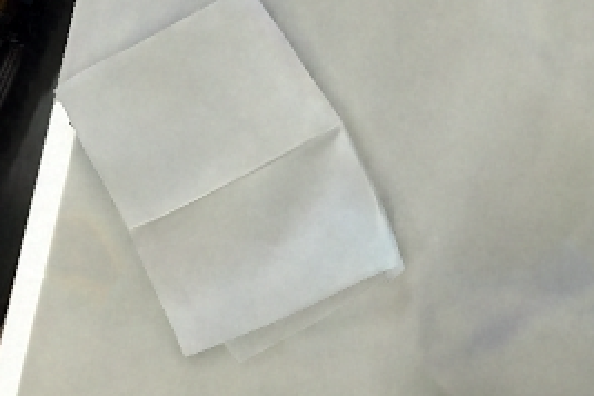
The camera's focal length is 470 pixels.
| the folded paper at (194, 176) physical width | 12 cm |
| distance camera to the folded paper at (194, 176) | 23 cm |
